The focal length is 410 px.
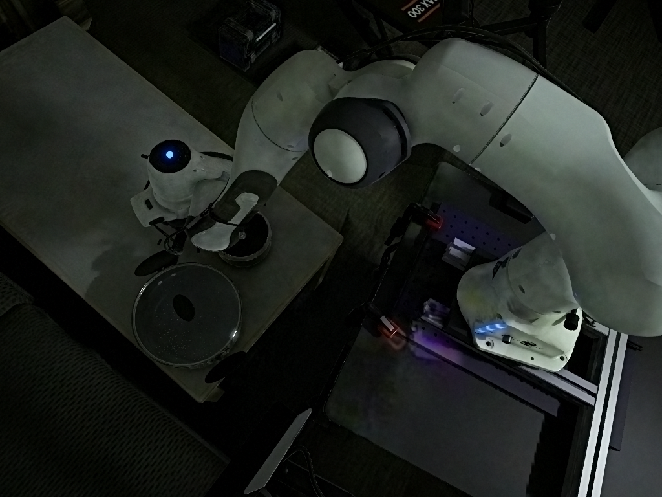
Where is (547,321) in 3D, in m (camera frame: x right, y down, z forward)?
(0.320, 0.108, 0.602)

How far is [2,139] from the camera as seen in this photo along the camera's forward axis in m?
1.089

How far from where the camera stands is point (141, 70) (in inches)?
69.60

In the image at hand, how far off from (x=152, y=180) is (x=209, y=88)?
123.3 cm

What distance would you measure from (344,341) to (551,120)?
1.204 m

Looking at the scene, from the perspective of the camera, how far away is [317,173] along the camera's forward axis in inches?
67.87

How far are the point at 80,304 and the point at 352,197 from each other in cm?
107.4

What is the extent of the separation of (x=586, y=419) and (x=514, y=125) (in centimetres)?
58.8

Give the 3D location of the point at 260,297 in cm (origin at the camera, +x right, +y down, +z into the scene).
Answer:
(-18.0, 12.6, 104.8)

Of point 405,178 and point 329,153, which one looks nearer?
point 329,153

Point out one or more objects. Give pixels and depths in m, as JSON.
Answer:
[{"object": "dark block", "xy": [231, 37], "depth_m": 1.719}, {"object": "clear glass lid", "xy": [168, 326], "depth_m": 0.859}]

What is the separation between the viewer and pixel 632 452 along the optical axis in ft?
2.421

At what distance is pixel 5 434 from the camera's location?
2.807 ft

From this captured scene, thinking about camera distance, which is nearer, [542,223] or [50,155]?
[542,223]

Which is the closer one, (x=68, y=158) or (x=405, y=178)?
(x=68, y=158)

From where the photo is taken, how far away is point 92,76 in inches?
47.45

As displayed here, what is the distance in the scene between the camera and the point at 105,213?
1061 mm

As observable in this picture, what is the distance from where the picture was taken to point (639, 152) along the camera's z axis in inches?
17.33
